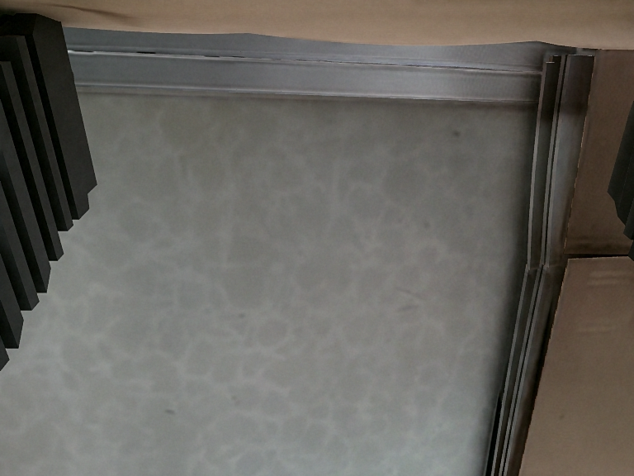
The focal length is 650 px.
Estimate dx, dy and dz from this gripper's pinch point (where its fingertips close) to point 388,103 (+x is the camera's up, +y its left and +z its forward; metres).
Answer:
(0.029, -0.020, 0.141)

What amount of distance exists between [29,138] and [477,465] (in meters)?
0.255

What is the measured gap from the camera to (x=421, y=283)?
0.243m

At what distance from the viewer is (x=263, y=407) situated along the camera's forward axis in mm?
241

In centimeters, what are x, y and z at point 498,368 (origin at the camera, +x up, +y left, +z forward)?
(-5.3, -7.3, 26.4)

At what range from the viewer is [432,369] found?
25.6 centimetres

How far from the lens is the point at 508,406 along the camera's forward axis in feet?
0.857

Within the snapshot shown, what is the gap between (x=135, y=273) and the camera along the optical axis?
0.214 metres

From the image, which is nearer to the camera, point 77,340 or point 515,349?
point 77,340

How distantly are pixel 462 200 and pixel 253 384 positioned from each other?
0.101 metres

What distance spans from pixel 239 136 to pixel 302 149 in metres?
0.021

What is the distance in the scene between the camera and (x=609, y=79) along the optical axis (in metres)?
0.218

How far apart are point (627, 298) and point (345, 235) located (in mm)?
109

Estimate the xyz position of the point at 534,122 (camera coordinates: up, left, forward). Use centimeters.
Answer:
(4.2, -7.9, 23.6)

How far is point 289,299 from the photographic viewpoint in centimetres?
23.1

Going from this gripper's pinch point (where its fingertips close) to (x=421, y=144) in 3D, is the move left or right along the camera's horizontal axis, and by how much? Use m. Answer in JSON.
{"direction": "right", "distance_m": 0.032}

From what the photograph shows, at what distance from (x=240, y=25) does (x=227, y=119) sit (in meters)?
0.135

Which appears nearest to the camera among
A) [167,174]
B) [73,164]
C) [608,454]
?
[73,164]

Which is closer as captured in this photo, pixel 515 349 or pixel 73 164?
pixel 73 164

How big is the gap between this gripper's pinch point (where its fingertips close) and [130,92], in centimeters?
13.6

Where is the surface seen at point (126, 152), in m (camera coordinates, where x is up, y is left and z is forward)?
(0.026, 0.059, 0.202)

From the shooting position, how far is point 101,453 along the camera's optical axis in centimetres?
23.0

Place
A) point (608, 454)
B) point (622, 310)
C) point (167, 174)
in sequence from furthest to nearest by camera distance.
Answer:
point (608, 454) > point (622, 310) > point (167, 174)

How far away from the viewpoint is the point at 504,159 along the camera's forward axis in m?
0.238

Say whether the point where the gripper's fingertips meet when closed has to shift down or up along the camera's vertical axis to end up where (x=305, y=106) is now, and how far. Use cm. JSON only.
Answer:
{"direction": "up", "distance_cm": 2.7}

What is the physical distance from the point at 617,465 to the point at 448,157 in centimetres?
15.1

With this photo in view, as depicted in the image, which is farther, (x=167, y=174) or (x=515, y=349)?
(x=515, y=349)
